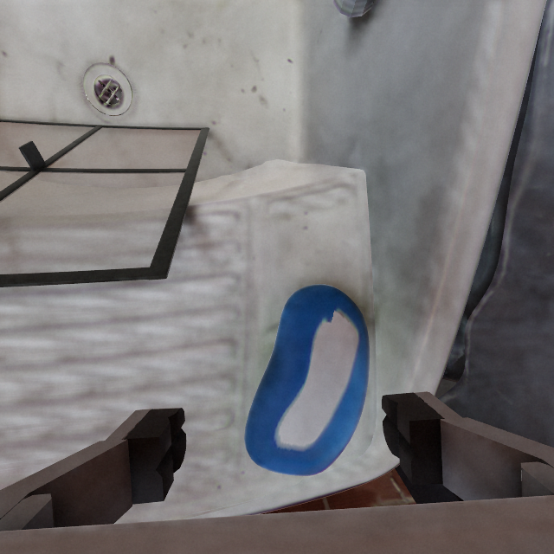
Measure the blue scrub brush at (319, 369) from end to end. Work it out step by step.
Actual span ≈ 10.0 cm
Edges: (285, 474), (344, 293)
Span in the image = sqrt((344 - 285)^2 + (474 - 293)^2) = 190 px
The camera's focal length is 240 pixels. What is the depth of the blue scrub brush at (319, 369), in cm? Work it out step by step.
Distance from the camera = focal length * actual span / span in the image = 240 * 10.0 / 190 = 12.6 cm
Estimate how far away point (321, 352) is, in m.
0.13
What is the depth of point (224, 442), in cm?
16.4
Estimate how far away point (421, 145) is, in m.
0.13
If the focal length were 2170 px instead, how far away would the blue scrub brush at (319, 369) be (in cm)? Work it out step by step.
Distance from the camera = focal length * actual span / span in the image = 2170 * 10.0 / 190 = 114.2 cm
